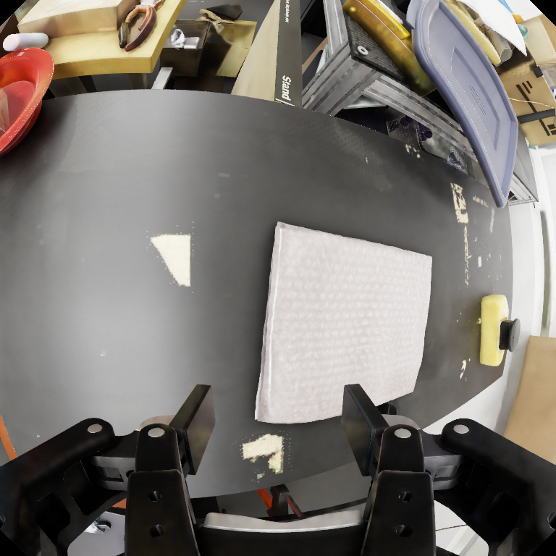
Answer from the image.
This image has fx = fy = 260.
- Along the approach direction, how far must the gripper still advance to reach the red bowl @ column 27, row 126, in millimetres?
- around 45 mm
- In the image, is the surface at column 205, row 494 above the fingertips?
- no
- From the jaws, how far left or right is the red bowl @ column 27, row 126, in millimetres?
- 275 mm to the left
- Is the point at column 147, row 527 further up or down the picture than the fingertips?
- down
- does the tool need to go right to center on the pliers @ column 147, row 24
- no
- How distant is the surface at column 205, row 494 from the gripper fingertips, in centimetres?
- around 27.2 cm
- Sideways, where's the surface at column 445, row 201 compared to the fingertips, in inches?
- 11.6 in to the right
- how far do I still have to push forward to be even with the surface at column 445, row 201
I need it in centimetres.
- around 26.7 cm
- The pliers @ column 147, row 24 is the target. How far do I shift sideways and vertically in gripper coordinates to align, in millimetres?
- 155 mm to the left, 356 mm up
